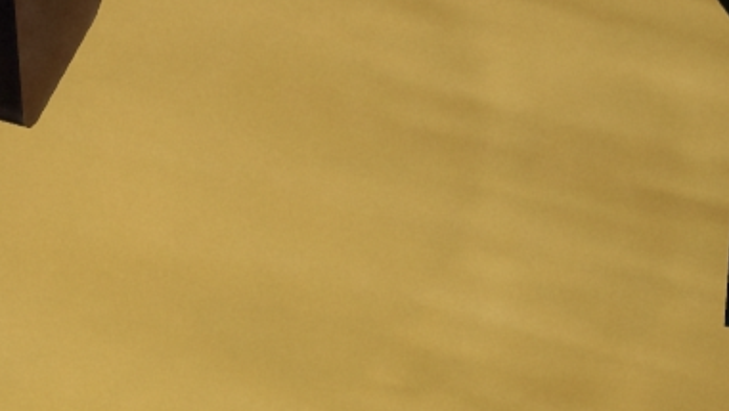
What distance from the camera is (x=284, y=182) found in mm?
747

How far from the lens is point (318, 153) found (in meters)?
0.750

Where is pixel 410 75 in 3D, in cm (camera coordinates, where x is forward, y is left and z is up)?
(75.7, -0.8, 2.2)

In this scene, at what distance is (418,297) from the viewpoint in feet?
2.418

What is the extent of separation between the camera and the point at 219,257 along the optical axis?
74.1 cm

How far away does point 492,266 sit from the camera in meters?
0.740

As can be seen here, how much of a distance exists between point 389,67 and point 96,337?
6.9 cm

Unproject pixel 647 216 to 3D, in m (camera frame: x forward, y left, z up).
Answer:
(0.743, -0.047, -0.002)

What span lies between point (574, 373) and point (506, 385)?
0.037ft

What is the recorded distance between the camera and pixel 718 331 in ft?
2.406

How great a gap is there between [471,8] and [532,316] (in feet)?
0.193

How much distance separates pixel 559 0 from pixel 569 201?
3.8cm

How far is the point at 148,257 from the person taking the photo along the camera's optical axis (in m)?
0.741

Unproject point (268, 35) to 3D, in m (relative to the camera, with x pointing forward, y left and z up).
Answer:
(0.761, 0.016, 0.029)

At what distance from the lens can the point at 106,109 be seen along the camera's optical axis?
2.474 feet

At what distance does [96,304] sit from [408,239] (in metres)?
0.052

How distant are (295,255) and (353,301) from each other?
0.013 m

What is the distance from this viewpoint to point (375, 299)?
0.737m
